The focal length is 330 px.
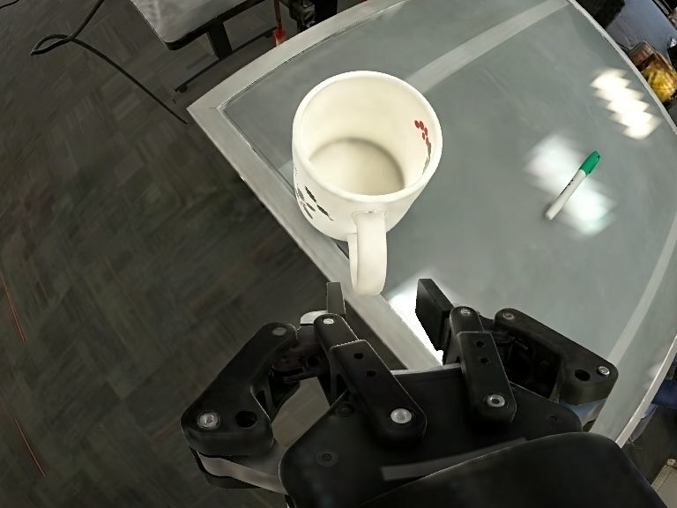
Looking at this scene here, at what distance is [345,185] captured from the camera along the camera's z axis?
27.3cm

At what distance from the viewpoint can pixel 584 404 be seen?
76 millimetres

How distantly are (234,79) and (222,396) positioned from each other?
0.308m

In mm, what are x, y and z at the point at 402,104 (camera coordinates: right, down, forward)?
(43, -100, 201)

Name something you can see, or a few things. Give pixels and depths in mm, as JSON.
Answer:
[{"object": "pen", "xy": [576, 183], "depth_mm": 285}, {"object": "white mug", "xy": [359, 140], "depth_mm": 278}]

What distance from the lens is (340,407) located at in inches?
3.18

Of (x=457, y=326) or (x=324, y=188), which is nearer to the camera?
(x=457, y=326)

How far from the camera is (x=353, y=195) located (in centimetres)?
16.9

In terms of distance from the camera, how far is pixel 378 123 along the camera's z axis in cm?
24.1

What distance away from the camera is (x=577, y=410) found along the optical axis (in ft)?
0.245

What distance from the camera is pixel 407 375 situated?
0.093 metres

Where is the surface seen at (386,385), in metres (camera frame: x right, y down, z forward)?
(0.013, 0.034, 0.080)

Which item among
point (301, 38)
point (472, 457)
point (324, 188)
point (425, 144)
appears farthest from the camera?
point (301, 38)

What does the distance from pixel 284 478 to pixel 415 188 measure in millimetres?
151

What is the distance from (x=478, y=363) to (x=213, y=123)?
0.298 m

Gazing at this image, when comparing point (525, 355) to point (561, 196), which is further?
point (561, 196)

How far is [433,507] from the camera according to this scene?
1.28 inches

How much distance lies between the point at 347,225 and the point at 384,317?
0.094 metres
